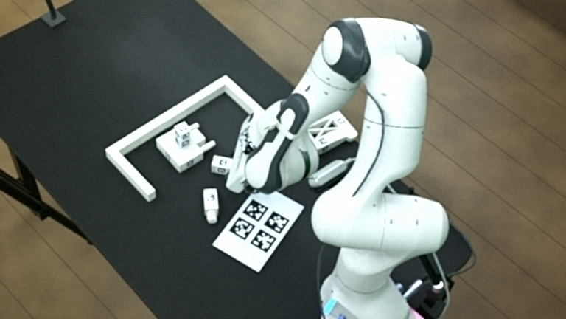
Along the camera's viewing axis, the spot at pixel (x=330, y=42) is 4.5 feet out.
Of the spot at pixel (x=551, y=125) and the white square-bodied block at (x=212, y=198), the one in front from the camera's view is the white square-bodied block at (x=212, y=198).
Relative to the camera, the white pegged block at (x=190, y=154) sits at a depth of 6.2 feet.
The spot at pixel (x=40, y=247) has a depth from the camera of 8.4 feet.
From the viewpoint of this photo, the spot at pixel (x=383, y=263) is 4.8 feet away.
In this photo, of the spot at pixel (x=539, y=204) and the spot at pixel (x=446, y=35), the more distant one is the spot at pixel (x=446, y=35).
